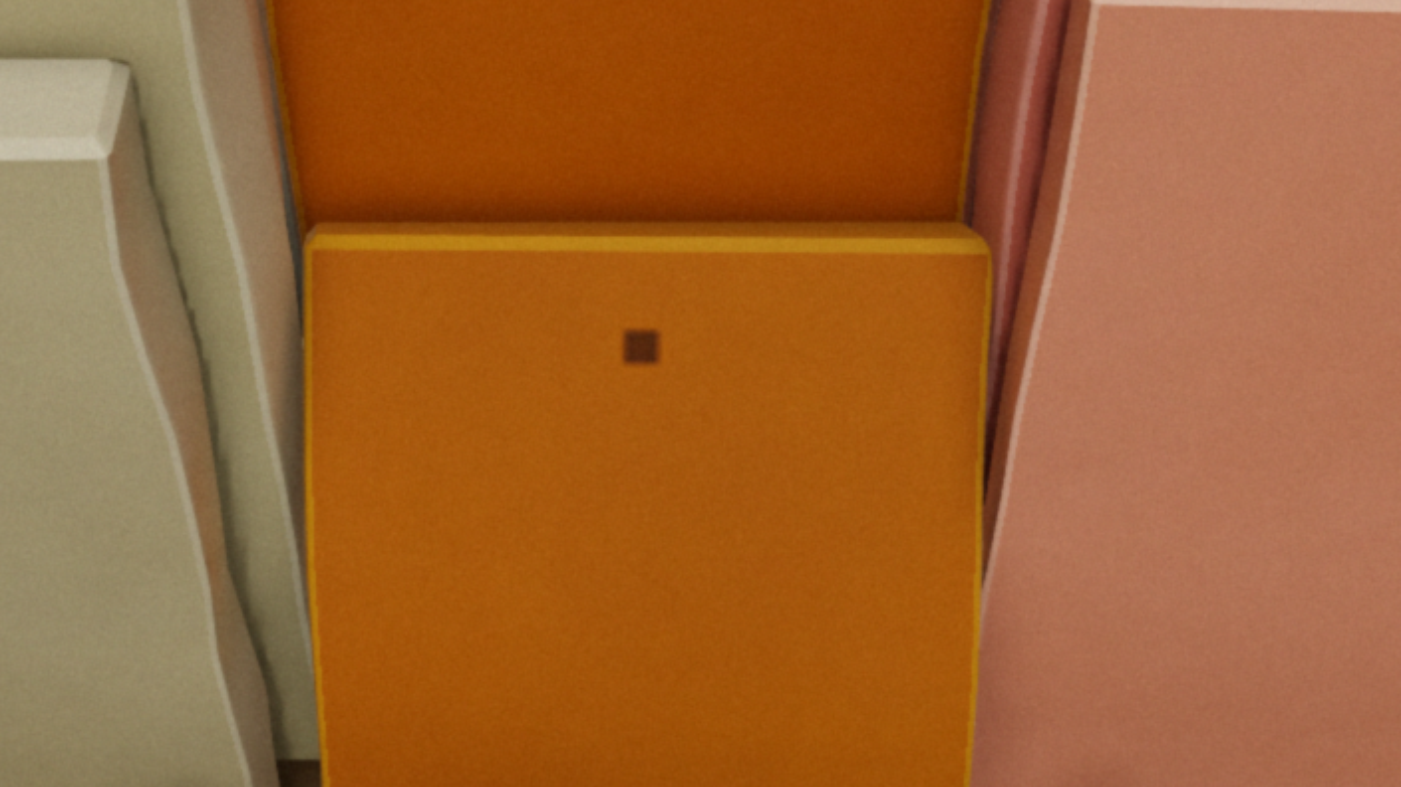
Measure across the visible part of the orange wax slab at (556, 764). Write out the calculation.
Real size ≈ 4.9 cm
Endpoints: (319, 764), (971, 764)
Size in the image = 971 - 319 = 652 px
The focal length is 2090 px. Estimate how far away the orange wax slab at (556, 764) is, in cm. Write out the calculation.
Distance from the camera = focal length * real size / size in the image = 2090 * 4.9 / 652 = 15.7 cm
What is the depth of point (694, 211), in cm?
15.6
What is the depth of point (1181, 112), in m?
0.130
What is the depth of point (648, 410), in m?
0.152
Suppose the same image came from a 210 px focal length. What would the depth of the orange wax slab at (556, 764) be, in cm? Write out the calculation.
Distance from the camera = focal length * real size / size in the image = 210 * 4.9 / 652 = 1.6 cm
